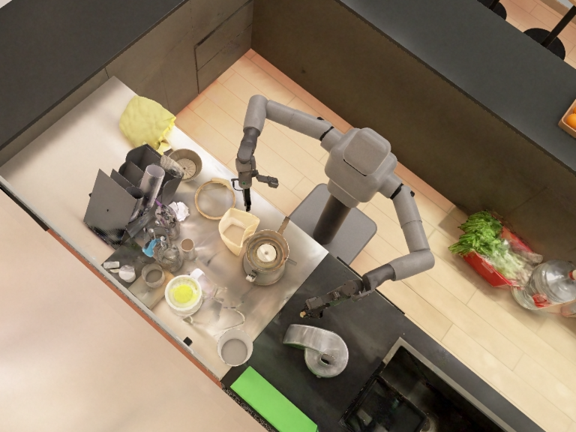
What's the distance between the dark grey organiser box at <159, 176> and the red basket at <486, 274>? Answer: From the dark grey organiser box at <159, 176> to the red basket at <486, 274> it is 2.23 meters.
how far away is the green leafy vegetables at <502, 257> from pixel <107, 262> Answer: The 3D distance between pixel <107, 262> and the green leafy vegetables at <502, 257> comes to 2.35 meters.
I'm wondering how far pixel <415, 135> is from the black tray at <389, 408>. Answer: The black tray at <389, 408> and pixel <415, 135> sit about 1.78 meters from each other.
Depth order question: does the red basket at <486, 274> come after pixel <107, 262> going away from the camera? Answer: Yes
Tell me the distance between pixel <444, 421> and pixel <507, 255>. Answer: The distance of pixel <444, 421> from pixel <507, 255> is about 1.23 meters.
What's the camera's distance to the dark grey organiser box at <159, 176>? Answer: From where the picture was taken, the dark grey organiser box at <159, 176> is about 2.35 meters away.
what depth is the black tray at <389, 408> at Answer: The black tray at <389, 408> is at a depth of 2.32 meters.
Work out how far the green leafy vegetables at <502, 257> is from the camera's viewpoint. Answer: Seen from the camera, the green leafy vegetables at <502, 257> lies at a depth of 3.28 meters.
